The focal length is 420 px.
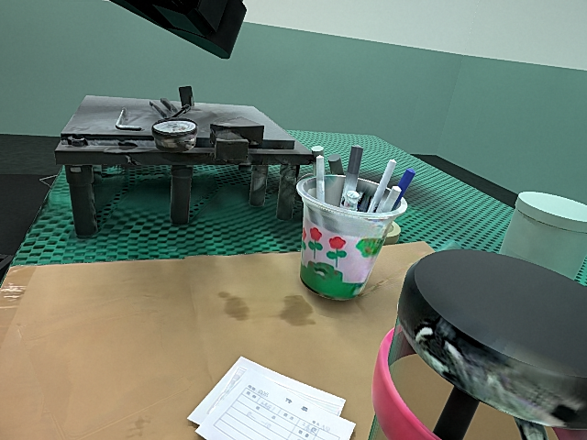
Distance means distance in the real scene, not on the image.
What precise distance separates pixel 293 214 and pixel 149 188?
27.3 cm

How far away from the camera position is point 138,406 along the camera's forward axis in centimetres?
33.4

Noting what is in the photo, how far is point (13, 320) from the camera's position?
0.404 metres

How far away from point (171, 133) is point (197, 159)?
7.9cm

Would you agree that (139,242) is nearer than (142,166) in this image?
Yes

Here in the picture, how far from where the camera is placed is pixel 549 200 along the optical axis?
570 millimetres

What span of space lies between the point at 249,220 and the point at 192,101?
0.245 m

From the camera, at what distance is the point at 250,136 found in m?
0.592

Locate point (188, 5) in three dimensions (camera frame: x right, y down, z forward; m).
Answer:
(-0.150, -0.306, 0.593)

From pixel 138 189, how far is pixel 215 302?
1.251ft

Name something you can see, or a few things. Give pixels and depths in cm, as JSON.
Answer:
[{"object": "raised platform", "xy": [184, 132], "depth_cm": 52.0}, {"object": "paper slip", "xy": [200, 413], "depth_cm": 33.1}, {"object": "marker", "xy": [348, 181], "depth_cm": 53.8}]

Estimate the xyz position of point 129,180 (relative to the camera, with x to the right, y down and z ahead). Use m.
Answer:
(-0.314, -0.077, 0.800)

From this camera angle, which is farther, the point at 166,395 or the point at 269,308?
the point at 269,308

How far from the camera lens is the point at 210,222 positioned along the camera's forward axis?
67.7cm

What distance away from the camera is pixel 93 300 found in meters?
0.448

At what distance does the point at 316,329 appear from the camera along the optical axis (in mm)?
453

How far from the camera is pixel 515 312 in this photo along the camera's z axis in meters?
0.159

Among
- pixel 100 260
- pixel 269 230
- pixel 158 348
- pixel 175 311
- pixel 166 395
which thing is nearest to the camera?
pixel 166 395
